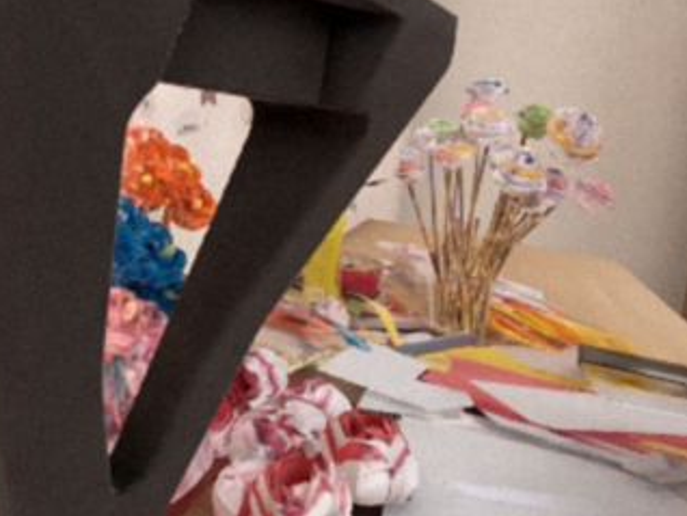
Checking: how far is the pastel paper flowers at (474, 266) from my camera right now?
Approximately 77 centimetres

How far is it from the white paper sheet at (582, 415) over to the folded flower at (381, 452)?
Approximately 23 centimetres

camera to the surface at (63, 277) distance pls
Approximately 4 centimetres

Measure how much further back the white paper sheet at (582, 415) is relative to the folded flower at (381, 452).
Approximately 17 centimetres

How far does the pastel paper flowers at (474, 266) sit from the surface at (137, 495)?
Approximately 72 centimetres

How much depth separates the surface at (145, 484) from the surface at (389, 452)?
Approximately 28 centimetres

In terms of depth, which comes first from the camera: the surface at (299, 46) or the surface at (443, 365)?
The surface at (299, 46)

